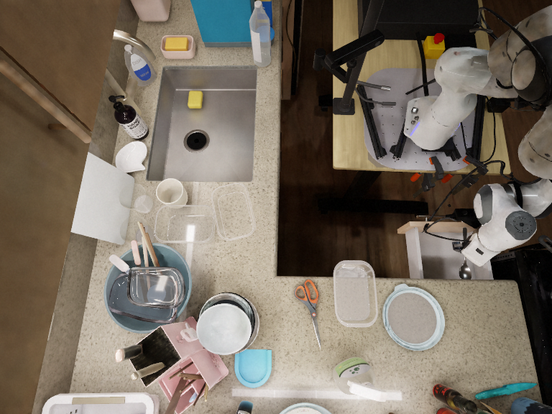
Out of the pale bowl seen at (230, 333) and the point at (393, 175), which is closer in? The pale bowl seen at (230, 333)
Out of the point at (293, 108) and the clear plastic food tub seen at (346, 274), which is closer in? The clear plastic food tub seen at (346, 274)
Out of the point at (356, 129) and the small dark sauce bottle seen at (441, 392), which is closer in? The small dark sauce bottle seen at (441, 392)
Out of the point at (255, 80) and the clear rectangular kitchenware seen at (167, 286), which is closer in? The clear rectangular kitchenware seen at (167, 286)
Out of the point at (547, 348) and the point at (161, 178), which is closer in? The point at (547, 348)
